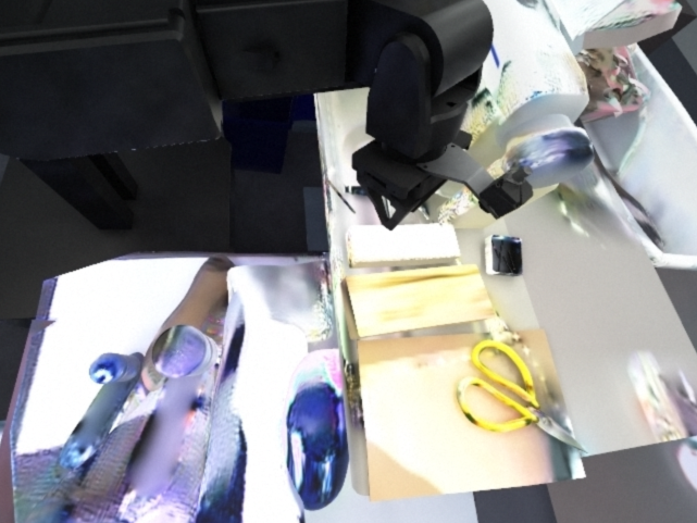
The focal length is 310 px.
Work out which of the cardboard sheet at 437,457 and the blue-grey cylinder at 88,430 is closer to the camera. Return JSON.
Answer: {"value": "cardboard sheet"}
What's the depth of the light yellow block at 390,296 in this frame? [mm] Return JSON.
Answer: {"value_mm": 382}
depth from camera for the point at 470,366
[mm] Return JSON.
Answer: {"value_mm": 413}
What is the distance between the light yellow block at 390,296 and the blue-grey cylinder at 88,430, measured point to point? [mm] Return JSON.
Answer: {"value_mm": 496}
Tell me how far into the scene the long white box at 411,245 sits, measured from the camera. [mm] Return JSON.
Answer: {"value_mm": 419}
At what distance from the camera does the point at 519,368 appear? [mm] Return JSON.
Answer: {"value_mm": 424}
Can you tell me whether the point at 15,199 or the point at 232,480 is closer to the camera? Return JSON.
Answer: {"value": "point at 232,480"}
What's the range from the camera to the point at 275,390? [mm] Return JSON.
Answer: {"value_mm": 445}
